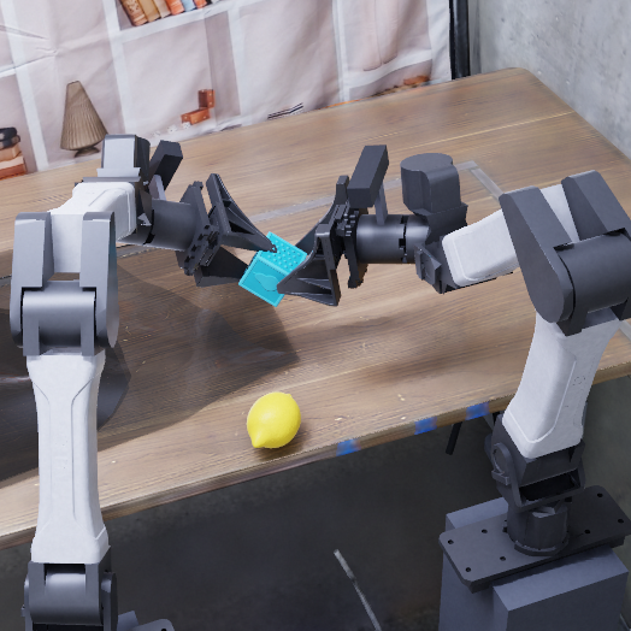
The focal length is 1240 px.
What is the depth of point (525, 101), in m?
2.066
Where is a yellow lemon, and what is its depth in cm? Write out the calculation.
Location: (281, 419)
Edges: (246, 420), (301, 420)
Span in the image = 301 - 246 = 55 px
Actual span ≈ 6.4 cm
Distance = focal length × actual span / span in the image = 1240 × 6.4 / 55 = 144.3 cm
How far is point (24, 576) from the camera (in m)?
2.458
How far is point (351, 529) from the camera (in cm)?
249.4
